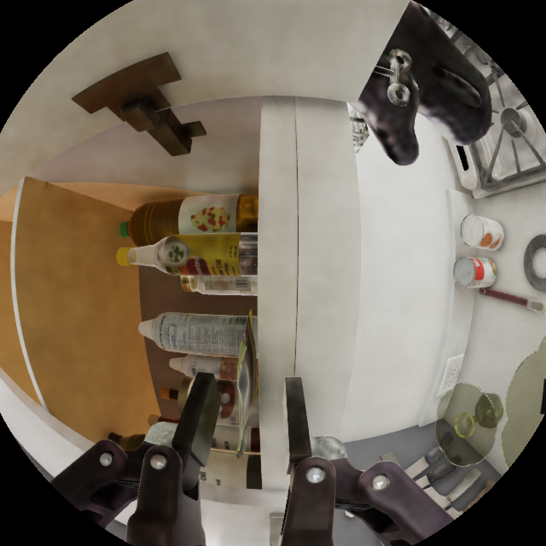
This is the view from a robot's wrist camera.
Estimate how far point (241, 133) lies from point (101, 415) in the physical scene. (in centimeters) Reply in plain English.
~44.8 cm
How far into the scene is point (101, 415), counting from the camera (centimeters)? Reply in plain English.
21.3 cm, roughly.
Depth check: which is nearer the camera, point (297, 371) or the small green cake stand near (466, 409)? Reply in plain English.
Pretty sure it's point (297, 371).
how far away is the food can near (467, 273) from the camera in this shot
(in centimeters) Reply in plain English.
The camera is 33.0 cm from the food can near (467, 273).
